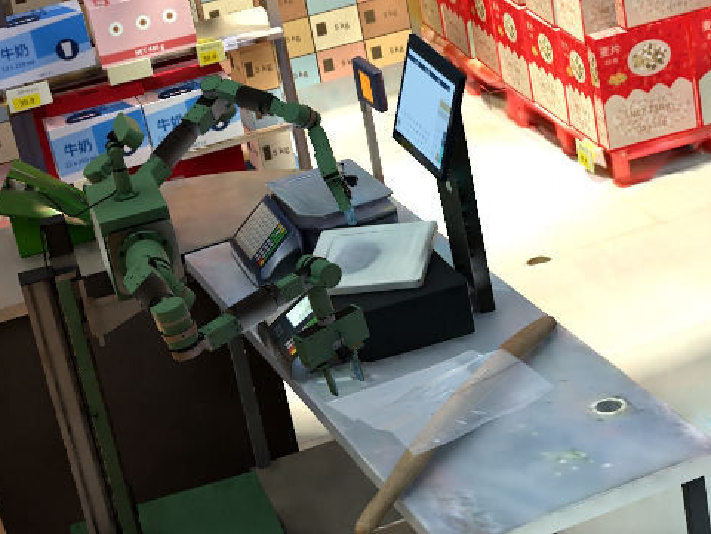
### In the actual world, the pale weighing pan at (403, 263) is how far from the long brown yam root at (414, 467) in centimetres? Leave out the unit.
76

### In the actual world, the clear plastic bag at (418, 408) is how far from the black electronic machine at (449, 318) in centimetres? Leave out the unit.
41

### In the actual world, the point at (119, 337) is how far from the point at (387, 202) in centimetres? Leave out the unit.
88

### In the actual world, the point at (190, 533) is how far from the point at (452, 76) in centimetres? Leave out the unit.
144

